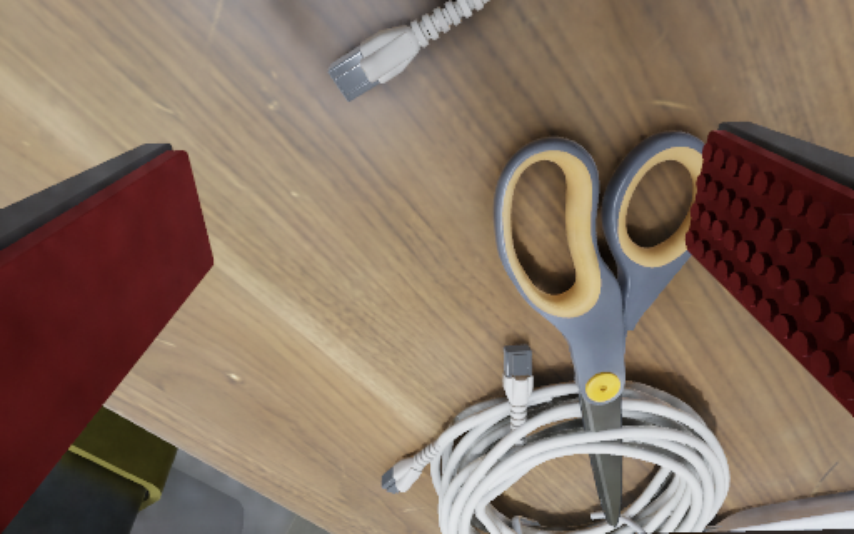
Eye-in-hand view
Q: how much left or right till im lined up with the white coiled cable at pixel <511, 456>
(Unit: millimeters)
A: Roughly 36 mm to the right.
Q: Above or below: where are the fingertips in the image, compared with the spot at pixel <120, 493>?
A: In the image, the fingertips are above the spot at pixel <120, 493>.
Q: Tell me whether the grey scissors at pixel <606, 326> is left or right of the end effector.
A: right
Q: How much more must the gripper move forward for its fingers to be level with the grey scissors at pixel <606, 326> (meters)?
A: Close to 0.079 m.
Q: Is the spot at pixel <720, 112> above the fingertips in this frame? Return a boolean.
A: True.
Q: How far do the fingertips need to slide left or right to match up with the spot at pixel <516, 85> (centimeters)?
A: Looks like 2.7 cm to the right.
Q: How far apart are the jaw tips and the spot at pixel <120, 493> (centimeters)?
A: It measures 40.9 cm.
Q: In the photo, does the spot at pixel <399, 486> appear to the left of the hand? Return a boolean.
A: True
